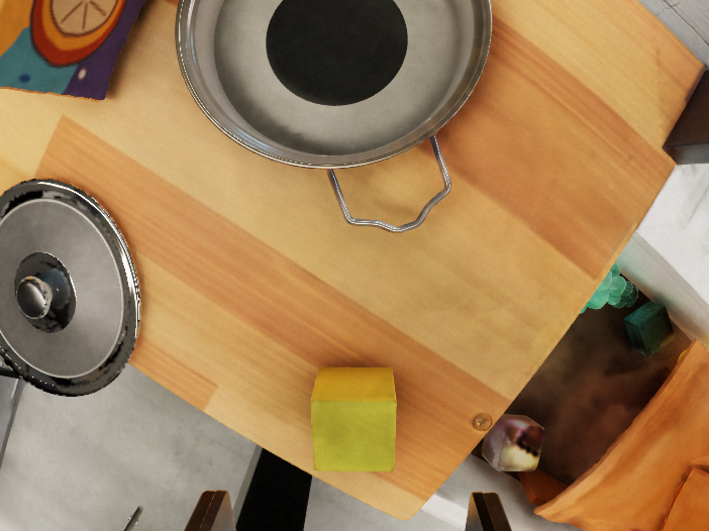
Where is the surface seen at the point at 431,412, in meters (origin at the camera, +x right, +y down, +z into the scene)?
(0.032, 0.060, 0.188)

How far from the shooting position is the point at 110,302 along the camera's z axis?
0.596 ft

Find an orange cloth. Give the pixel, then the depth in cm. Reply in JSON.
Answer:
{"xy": [663, 498], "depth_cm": 22.4}

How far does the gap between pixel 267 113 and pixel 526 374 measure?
0.469 feet

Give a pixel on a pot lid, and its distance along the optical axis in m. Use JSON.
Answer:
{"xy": [54, 267], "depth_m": 0.177}

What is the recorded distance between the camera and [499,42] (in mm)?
161

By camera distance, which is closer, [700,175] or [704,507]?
[700,175]

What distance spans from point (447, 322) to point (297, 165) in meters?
0.08

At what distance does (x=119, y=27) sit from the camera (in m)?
0.15

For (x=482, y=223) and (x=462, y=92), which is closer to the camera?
(x=462, y=92)

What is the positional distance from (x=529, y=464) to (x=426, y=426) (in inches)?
4.29

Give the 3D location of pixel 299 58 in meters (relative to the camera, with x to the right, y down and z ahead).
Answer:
(-0.020, -0.075, 0.164)

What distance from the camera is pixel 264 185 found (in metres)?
0.17

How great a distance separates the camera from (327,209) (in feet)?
0.57

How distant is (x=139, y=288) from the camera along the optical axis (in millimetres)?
179

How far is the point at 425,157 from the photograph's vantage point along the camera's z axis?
0.17m

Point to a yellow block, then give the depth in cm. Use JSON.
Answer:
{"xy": [367, 426], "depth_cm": 15.7}

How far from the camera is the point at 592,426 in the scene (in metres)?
0.29

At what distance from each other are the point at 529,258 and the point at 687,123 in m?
0.09
